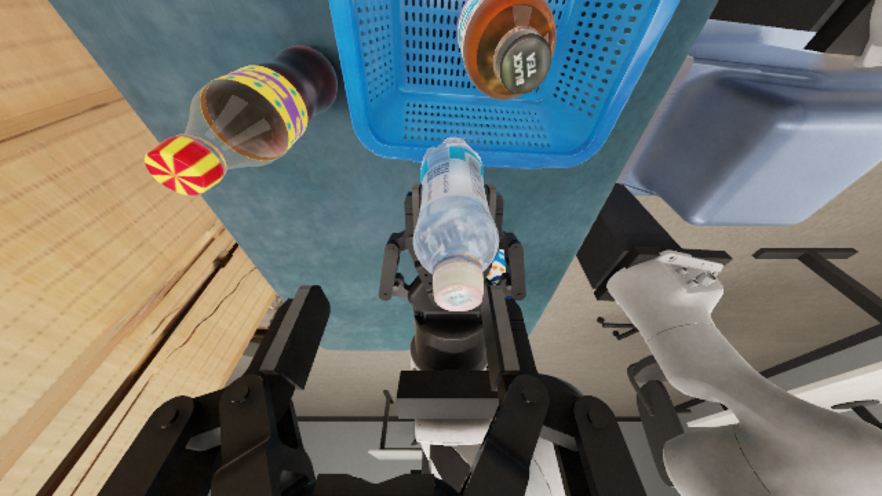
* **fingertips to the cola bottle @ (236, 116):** 17.5 centimetres
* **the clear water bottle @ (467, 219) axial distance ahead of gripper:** 5.3 centimetres
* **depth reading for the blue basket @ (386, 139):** 28.0 centimetres
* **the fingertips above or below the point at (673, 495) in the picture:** above
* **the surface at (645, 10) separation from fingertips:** 29.3 centimetres
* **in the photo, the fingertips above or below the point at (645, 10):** below
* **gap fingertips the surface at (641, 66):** 28.4 centimetres
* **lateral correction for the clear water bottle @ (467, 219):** right
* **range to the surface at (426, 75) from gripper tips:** 30.4 centimetres
